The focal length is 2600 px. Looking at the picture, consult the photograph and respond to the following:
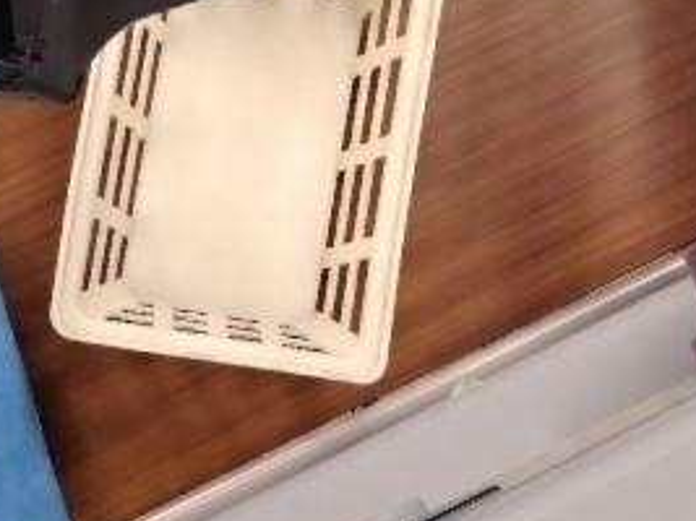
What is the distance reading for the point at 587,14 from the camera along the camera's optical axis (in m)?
0.843

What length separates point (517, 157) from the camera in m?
0.836

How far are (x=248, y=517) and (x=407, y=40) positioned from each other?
365mm

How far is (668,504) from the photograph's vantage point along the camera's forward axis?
342 mm

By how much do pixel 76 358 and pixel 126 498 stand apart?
4.6 centimetres

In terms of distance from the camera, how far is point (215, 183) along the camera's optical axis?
82.4 cm

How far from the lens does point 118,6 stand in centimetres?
58.4

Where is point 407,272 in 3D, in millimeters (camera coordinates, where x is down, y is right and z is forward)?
(4, 19, 828)

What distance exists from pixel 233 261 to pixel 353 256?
0.048 meters

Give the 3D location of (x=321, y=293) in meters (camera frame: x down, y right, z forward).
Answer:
(0.010, -0.008, 0.824)

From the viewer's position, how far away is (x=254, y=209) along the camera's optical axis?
82.4 cm

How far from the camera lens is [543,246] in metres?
0.833

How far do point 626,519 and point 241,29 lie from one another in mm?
506

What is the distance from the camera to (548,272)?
2.730 feet
